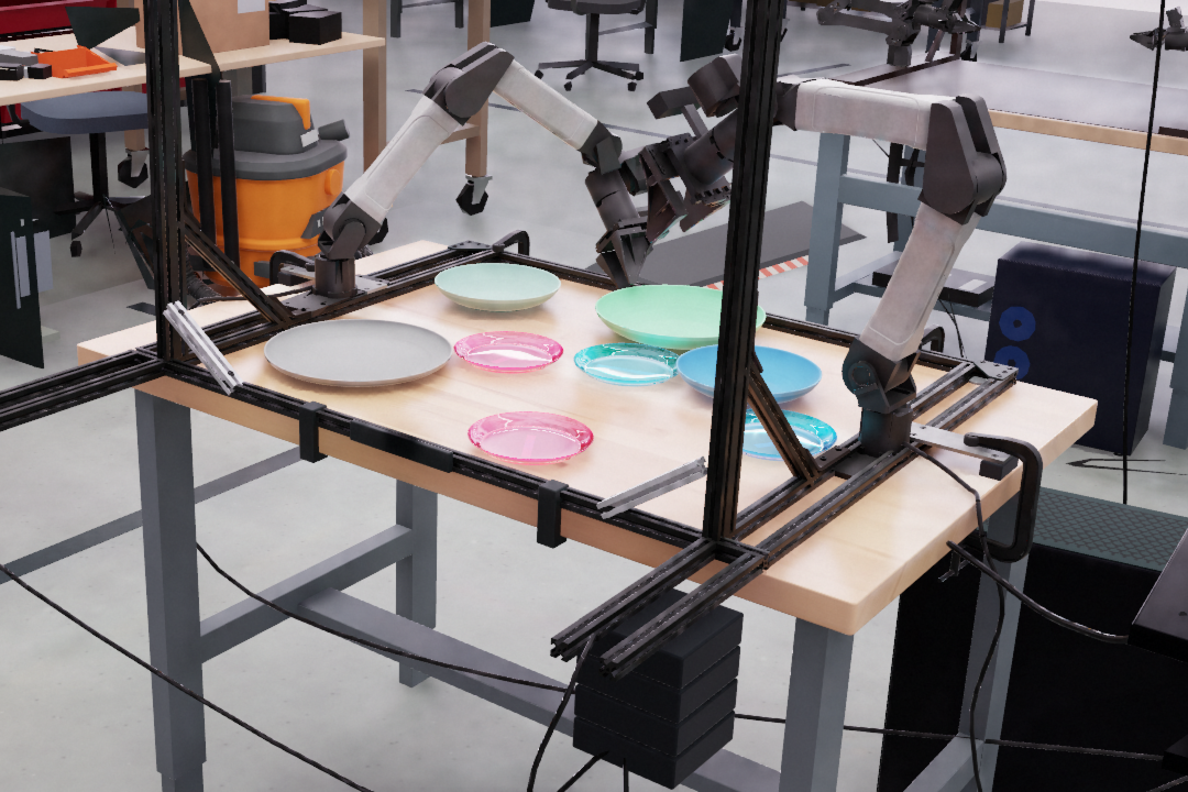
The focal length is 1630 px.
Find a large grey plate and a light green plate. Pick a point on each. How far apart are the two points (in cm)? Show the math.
Large grey plate: at (328, 349), depth ≈ 233.7 cm
Light green plate: at (482, 294), depth ≈ 260.8 cm
Gap in the image plane ≈ 23.3 cm
Depth gap = 260.8 - 233.7 = 27.1 cm
Total distance = √(gap in the image plane² + depth gap²) = √(23.3² + 27.1²) = 35.7 cm
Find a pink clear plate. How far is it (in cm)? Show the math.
Location: (553, 431)
Opposite edges: (468, 438), (594, 438)
Apparent size = 594 - 468 = 126 px
Physical size ≈ 15.6 cm
Depth = focal length × physical size / apparent size = 1630 × 15.6 / 126 = 201.8 cm
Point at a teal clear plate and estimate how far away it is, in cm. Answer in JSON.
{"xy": [606, 365], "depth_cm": 231.3}
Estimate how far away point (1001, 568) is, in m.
2.264
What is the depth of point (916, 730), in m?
2.621
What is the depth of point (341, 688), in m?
3.067
